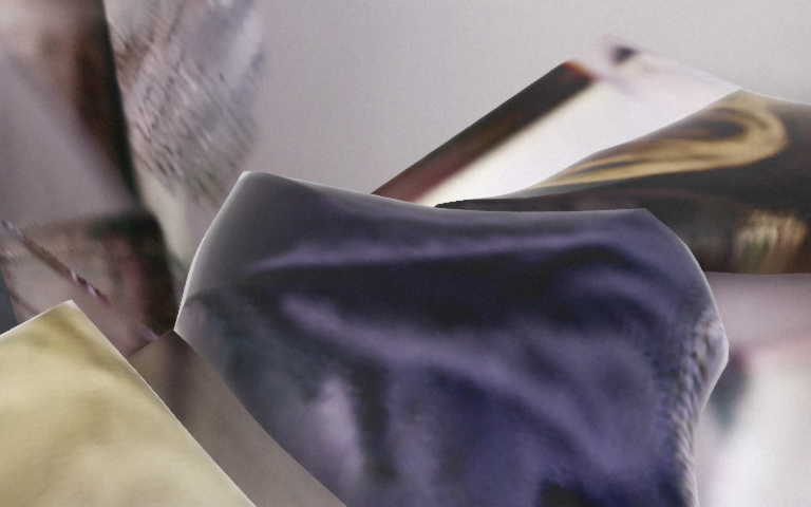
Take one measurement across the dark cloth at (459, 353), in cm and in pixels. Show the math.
Actual span ~ 11.2 cm
Edges: (174, 326), (719, 378)
Span in the image = sqrt((719 - 174)**2 + (378 - 326)**2) = 547 px
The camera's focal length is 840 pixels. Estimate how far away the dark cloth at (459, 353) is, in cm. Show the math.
Distance = focal length * actual span / span in the image = 840 * 11.2 / 547 = 17.2 cm
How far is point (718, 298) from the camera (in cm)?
22.5
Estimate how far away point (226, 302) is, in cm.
16.4
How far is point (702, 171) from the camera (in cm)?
22.0
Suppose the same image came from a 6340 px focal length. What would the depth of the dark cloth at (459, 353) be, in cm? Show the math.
Distance = focal length * actual span / span in the image = 6340 * 11.2 / 547 = 129.8 cm
